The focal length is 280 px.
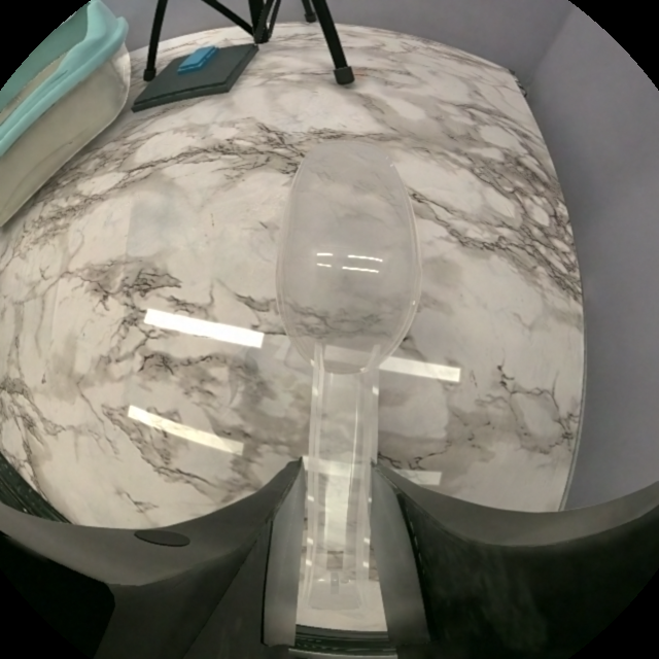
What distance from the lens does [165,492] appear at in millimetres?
130

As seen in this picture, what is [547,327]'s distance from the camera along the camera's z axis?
0.516 feet

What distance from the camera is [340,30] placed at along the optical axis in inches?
9.90

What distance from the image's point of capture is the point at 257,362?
149 millimetres

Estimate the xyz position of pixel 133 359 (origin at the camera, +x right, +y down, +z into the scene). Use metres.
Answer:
(-0.124, 0.019, 0.147)

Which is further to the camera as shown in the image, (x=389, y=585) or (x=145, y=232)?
(x=145, y=232)

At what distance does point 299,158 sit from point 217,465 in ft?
0.69

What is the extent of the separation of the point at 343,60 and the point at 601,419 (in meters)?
0.41

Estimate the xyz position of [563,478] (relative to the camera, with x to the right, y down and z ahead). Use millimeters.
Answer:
(172, 109, 134)

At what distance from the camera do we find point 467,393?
0.483 ft

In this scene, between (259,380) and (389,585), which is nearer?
(389,585)

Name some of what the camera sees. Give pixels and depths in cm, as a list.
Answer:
- clear plastic scoop (348, 326): 8.6 cm
- black tripod stand (336, 51): 17.0 cm
- blue rectangular block (202, 60): 19.4 cm

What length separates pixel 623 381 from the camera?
0.14m

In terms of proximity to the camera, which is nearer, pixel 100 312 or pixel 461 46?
pixel 100 312

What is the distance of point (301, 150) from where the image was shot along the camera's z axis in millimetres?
182

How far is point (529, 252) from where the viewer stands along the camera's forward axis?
0.556ft

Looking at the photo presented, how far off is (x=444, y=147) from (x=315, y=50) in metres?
0.23

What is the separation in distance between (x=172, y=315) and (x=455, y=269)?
17.9 centimetres
